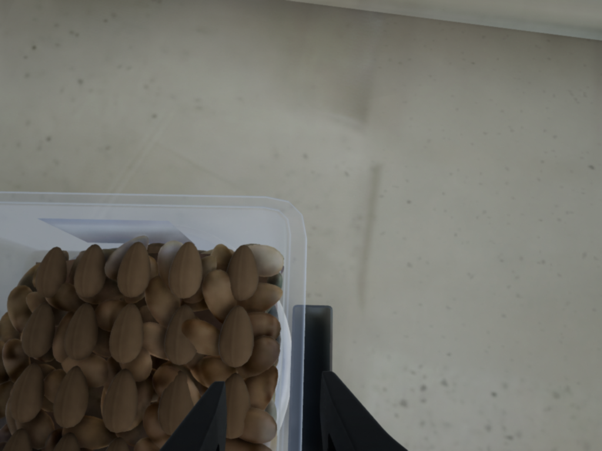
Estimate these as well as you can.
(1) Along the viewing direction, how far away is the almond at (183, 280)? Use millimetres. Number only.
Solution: 165
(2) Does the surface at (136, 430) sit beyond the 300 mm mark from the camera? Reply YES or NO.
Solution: NO
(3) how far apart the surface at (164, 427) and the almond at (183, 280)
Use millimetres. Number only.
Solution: 57
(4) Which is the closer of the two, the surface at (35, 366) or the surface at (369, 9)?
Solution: surface at (35, 366)
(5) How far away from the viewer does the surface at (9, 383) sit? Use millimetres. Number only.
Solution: 188
